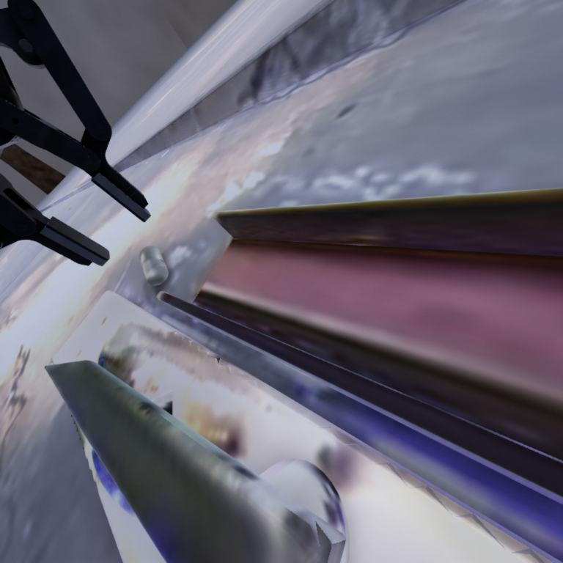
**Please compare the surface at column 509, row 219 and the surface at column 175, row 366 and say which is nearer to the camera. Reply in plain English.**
Of the surface at column 509, row 219 and the surface at column 175, row 366, the camera is closer to the surface at column 509, row 219.

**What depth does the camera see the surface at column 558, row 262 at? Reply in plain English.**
The photo places the surface at column 558, row 262 at a depth of 2.5 inches.

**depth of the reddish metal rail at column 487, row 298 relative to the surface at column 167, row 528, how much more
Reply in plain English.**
Compared with the surface at column 167, row 528, the reddish metal rail at column 487, row 298 is farther from the lens by 1.1 inches.

